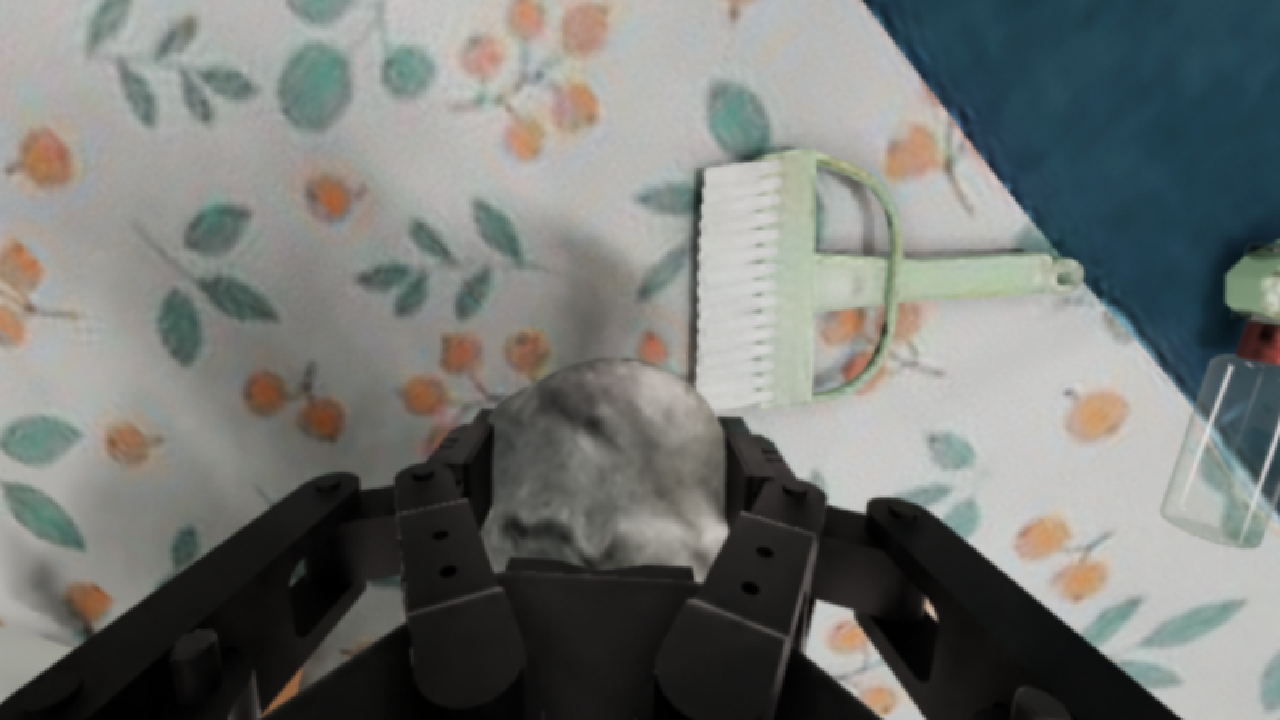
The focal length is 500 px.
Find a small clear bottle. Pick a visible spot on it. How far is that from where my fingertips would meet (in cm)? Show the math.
Where the fingertips would meet: at (609, 447), depth ≈ 15.1 cm
Small clear bottle: at (1217, 487), depth ≈ 20.1 cm
Ahead = object depth - fingertip depth = 20.1 - 15.1 = 5.0 cm
Right of the fingertips ≈ 24.6 cm
Down from the fingertips ≈ 3.1 cm
Total distance = sqrt(ahead^2 + right^2 + down^2) = sqrt(5.0^2 + 24.6^2 + 3.1^2) = 25.3 cm
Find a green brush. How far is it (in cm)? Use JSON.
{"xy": [762, 217], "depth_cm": 19.3}
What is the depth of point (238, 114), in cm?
21.1
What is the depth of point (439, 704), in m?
0.05
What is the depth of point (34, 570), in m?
0.26
